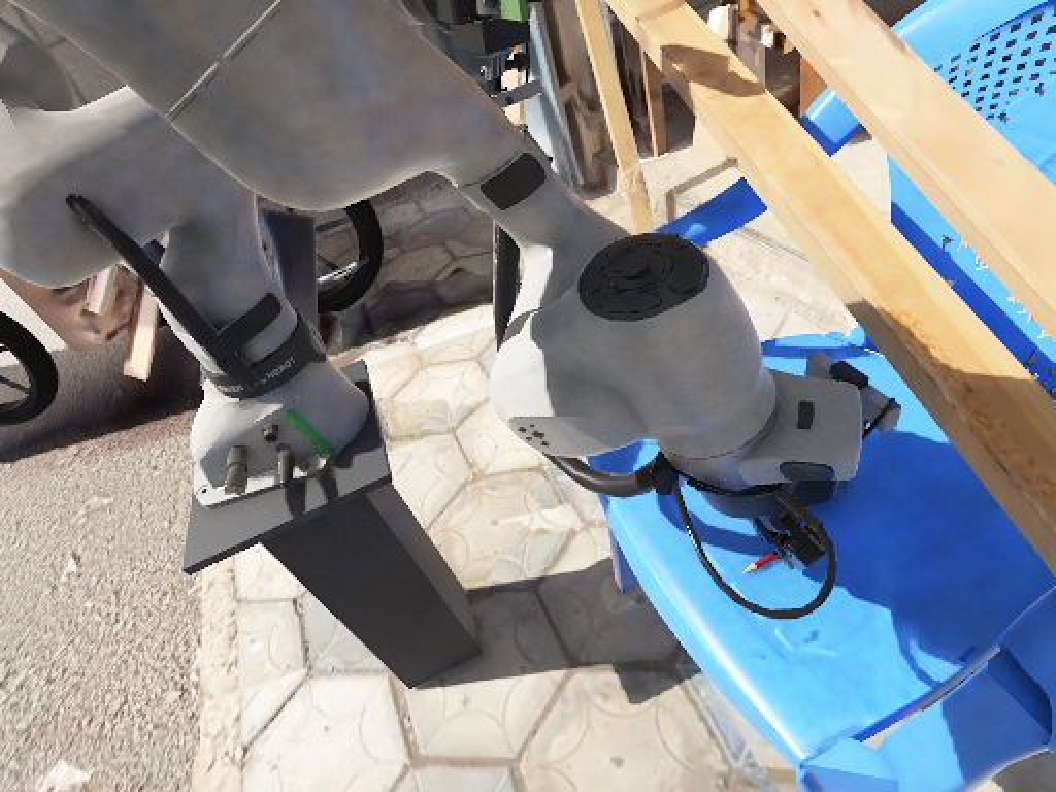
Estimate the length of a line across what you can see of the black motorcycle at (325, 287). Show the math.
Physical span ≈ 36.9 cm
Edge pixels: (320, 225), (331, 344)
Apparent span = √((331 − 320)² + (344 − 225)²) = 120 px
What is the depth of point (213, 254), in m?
0.569
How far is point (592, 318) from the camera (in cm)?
32.3
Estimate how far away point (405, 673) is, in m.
0.975
